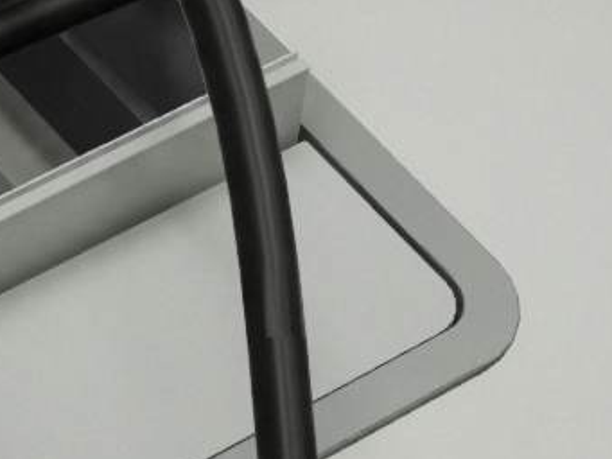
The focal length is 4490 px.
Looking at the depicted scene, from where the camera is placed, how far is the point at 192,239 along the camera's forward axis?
565mm

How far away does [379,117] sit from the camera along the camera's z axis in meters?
0.584

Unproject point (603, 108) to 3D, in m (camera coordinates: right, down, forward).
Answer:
(0.039, -0.016, 0.589)

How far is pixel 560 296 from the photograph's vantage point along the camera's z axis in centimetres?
56.7

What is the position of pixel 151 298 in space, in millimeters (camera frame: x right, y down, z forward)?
(-19, 9, 558)

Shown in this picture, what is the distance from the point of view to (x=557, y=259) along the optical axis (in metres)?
0.571

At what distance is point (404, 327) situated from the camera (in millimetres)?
560

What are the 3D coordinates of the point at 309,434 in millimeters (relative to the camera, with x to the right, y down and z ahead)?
(0, 21, 461)

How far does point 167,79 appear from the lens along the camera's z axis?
1.979 feet

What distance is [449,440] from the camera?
0.549 metres

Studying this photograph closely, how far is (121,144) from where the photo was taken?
21.91 inches

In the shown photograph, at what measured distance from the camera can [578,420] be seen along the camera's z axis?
554 mm
